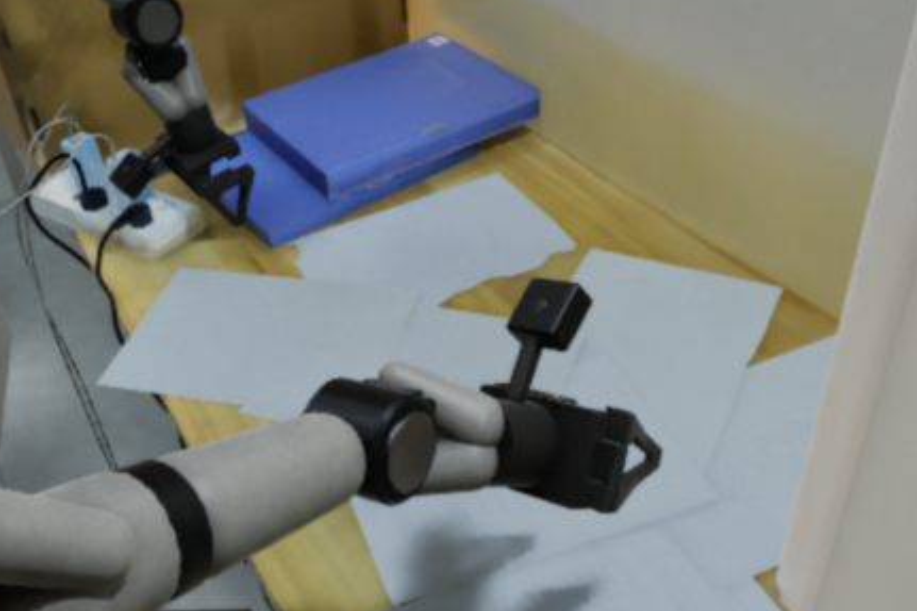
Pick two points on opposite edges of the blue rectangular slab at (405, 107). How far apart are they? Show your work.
Actual size ≈ 33.1 cm
Opposite edges: (276, 155), (508, 70)
Apparent size = √((508 - 276)² + (155 - 70)²) = 247 px
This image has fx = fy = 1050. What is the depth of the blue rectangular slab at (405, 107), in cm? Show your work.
Distance = focal length · actual size / apparent size = 1050 · 33.1 / 247 = 140.7 cm
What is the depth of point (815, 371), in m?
1.010
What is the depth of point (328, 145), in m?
1.299
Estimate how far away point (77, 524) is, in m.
0.395
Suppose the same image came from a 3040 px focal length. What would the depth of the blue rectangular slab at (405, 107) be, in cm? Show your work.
Distance = focal length · actual size / apparent size = 3040 · 33.1 / 247 = 407.4 cm
